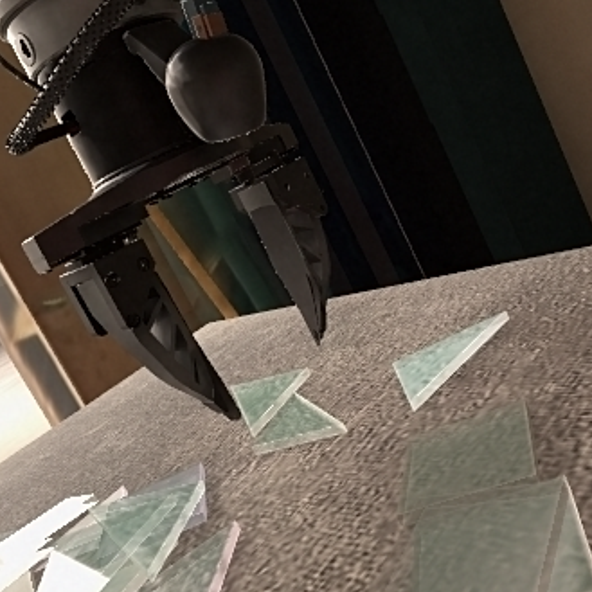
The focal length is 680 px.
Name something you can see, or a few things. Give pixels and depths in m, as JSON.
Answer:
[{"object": "glass triangle", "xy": [116, 535], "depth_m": 0.303}]

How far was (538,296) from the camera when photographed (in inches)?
14.41

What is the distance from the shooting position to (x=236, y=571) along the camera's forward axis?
0.263 m

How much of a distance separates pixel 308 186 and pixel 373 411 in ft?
0.386

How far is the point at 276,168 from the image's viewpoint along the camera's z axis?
34.7 centimetres

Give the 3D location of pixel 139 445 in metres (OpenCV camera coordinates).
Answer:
(-0.101, 0.097, 0.465)

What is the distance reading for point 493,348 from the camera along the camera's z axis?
13.10 inches

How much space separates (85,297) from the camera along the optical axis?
0.992 feet

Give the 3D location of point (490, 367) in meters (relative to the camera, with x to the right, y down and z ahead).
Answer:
(0.091, 0.033, 0.315)

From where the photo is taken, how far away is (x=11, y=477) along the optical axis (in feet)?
1.787

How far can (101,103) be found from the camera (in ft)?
0.936

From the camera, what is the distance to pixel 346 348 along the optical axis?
0.443 m
